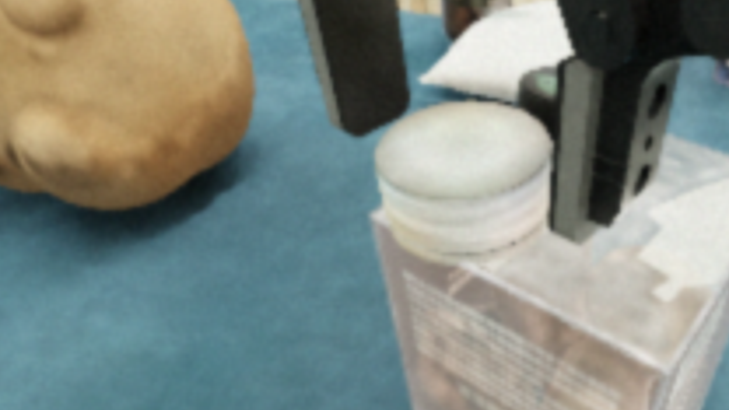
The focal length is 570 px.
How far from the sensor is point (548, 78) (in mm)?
159

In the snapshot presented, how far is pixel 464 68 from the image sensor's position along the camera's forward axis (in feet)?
1.373

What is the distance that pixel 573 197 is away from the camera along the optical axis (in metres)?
0.100

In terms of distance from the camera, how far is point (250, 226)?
13.64 inches

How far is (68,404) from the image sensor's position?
266 mm

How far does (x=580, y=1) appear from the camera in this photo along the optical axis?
3.19 inches

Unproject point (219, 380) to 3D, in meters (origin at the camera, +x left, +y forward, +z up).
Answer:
(0.054, 0.260, -0.076)

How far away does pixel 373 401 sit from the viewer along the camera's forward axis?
0.233 m

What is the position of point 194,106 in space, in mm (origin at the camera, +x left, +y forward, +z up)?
(73, 327, 45)

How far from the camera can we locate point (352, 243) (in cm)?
31.9

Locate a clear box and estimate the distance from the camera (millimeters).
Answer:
[625, 355], 98 millimeters

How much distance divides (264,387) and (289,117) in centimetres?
23.7
